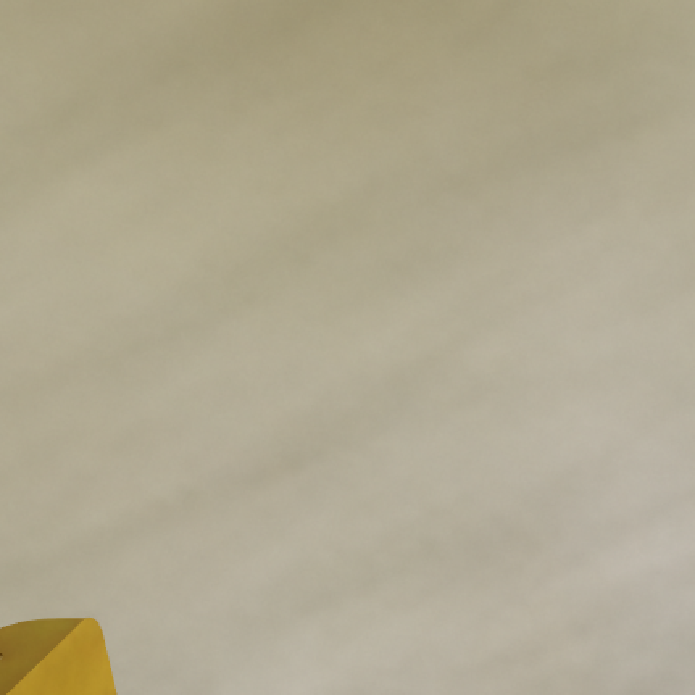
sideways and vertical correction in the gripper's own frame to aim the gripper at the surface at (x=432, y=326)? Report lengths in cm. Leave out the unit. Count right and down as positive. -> -1, 3
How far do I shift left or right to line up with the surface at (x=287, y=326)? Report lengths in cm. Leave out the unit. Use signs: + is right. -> -3
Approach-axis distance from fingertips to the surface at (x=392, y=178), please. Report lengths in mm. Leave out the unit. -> 107
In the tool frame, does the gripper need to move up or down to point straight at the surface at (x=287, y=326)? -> down
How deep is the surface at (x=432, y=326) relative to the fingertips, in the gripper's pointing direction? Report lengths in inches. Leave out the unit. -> 4
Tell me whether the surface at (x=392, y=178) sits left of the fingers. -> Yes
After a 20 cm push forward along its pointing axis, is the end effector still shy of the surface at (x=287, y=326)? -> No
